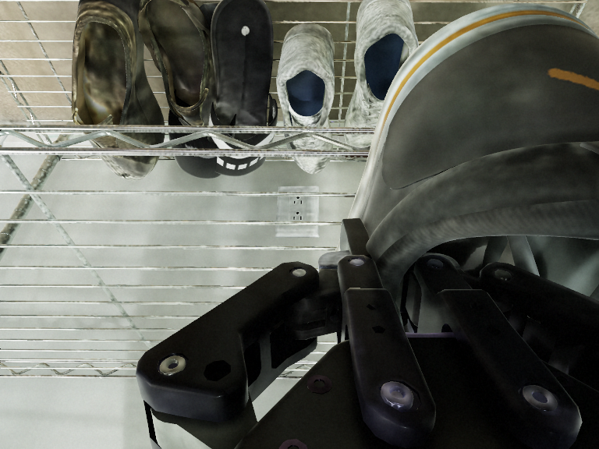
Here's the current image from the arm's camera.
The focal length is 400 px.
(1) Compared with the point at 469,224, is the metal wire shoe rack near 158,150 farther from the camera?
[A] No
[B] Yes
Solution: [B]
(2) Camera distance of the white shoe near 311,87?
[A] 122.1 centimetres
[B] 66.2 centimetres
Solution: [B]
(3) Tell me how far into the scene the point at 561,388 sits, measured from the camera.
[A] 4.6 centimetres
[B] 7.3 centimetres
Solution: [B]
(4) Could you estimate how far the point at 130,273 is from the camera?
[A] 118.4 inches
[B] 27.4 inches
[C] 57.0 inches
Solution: [B]
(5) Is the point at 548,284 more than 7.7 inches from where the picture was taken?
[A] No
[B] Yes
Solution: [A]
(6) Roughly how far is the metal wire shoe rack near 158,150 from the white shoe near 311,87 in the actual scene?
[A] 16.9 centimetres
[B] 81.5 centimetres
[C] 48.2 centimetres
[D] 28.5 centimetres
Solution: [C]
